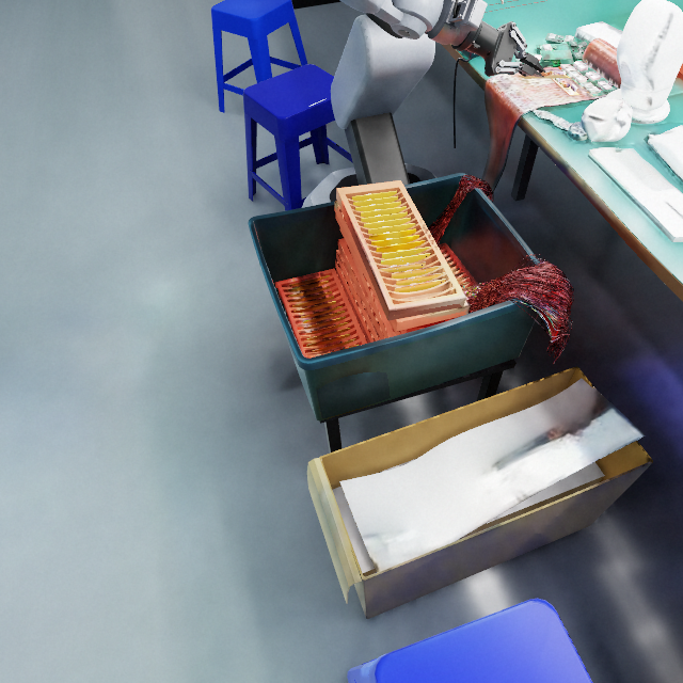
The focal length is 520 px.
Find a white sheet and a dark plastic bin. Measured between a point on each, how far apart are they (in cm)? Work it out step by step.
White sheet: at (469, 466), depth ≈ 115.7 cm
Dark plastic bin: at (295, 251), depth ≈ 124.9 cm
Offset in the image plane ≈ 63.1 cm
Depth offset = 124.9 - 115.7 = 9.2 cm
Total distance = √(offset in the image plane² + depth offset²) = √(63.1² + 9.2²) = 63.8 cm
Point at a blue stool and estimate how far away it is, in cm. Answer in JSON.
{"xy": [285, 108], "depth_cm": 175.1}
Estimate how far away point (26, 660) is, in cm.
119.6
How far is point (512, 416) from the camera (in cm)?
120.7
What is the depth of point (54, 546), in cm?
134.9
